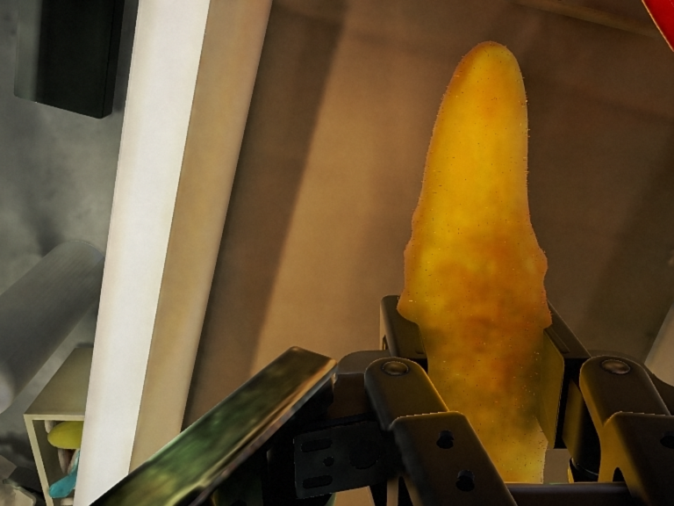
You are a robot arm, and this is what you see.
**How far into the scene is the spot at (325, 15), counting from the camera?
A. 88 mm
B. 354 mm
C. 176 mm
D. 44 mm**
C.

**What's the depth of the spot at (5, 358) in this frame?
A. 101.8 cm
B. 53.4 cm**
B.

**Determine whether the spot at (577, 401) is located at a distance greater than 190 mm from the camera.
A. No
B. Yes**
A.

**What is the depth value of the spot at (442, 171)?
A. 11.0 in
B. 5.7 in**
B.

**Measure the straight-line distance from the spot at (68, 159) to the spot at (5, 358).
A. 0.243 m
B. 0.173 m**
A.

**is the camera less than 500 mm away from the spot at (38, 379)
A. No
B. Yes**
A.

